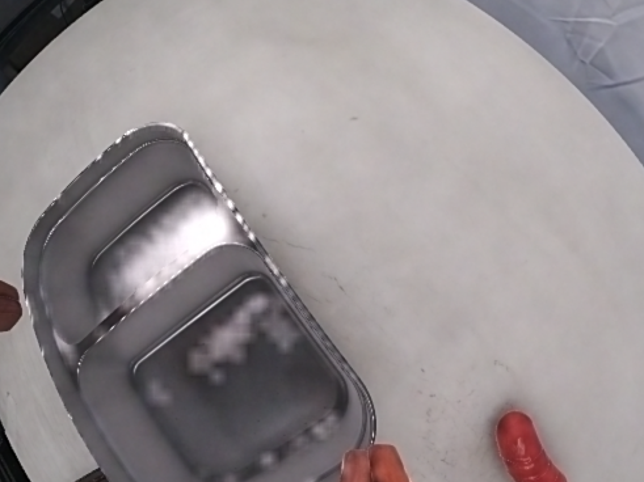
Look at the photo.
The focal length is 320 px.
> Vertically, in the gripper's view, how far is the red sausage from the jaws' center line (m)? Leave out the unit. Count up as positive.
-0.066
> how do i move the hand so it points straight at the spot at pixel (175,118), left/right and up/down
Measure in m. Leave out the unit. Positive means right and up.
-0.147, +0.147
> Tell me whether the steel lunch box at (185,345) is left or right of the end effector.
left
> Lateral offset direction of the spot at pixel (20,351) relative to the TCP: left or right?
left
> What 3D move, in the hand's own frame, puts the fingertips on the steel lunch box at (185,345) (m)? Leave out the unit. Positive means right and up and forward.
-0.108, -0.013, +0.098
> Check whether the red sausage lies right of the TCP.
yes
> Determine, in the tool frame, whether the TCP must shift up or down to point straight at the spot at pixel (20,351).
down
